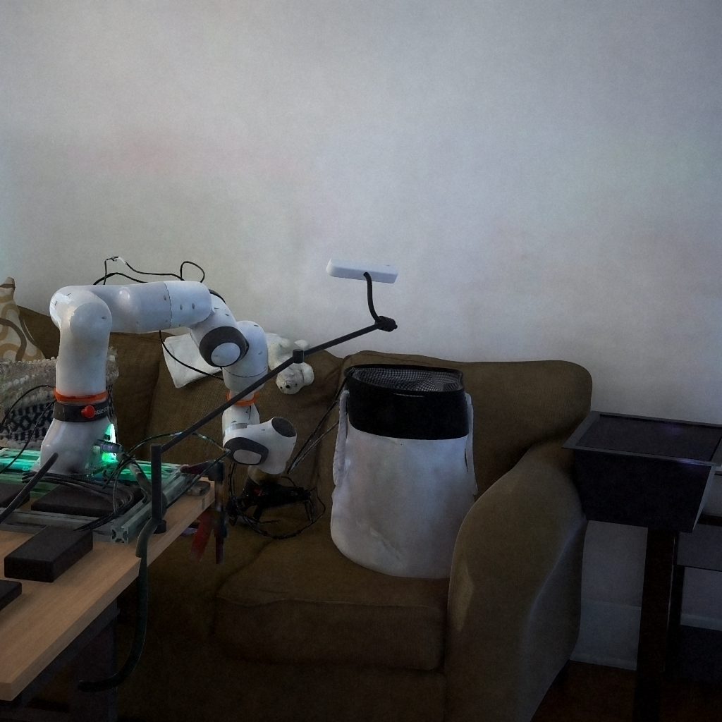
Q1. From where the camera stands, is the surface at 94,455 or the surface at 390,259 closer?
A1. surface at 94,455

Q2. Please determine how far apart the surface at 110,660 and the black clothes hanger at pixel 292,463 are. [m] Digits only.
A2. 0.64

Q3. camera to the dark bin at pixel 625,473 distance pls
[m] Digits only.
A3. 3.69

Q4. Camera-to-black clothes hanger at pixel 292,463 range in m? Digits only.
A4. 3.65

